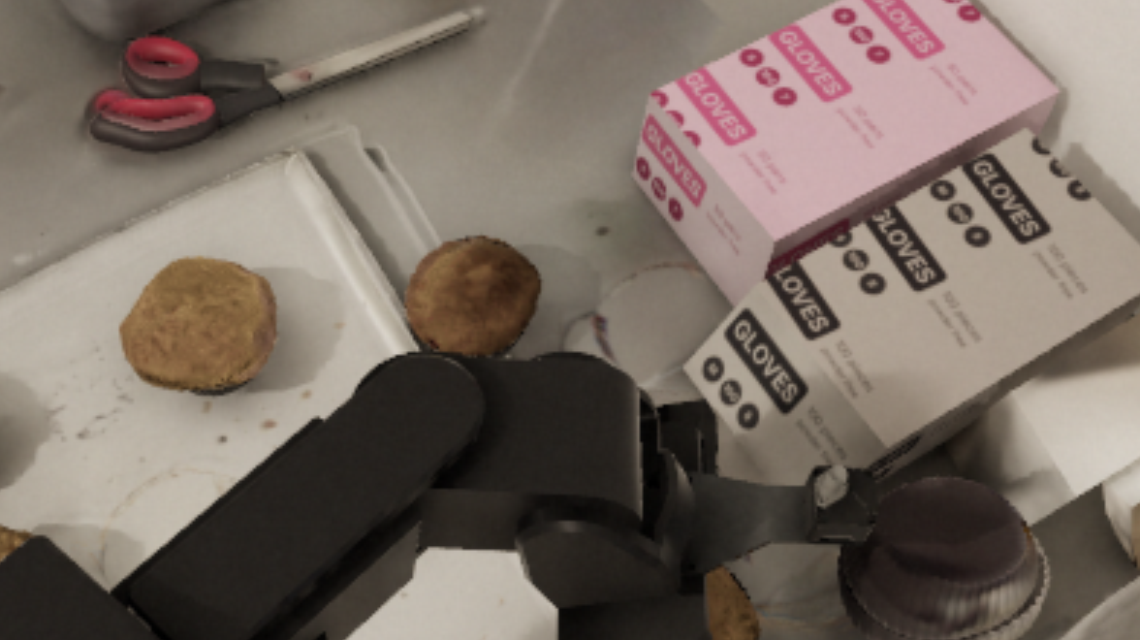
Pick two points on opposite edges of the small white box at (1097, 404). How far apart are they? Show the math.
Physical span ≈ 6.2 cm
Opposite edges: (1067, 356), (1133, 461)
Span in pixels = sqrt((1133 - 1067)^2 + (461 - 356)^2) = 124 px
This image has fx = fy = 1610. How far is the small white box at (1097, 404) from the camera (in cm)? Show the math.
Distance from the camera = focal length * physical span / span in pixels = 1610 * 6.2 / 124 = 80.5 cm
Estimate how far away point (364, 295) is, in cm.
90.8
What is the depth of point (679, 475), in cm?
64.9
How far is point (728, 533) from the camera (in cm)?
67.5
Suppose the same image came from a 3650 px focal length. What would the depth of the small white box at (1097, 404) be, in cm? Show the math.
Distance from the camera = focal length * physical span / span in pixels = 3650 * 6.2 / 124 = 182.5 cm
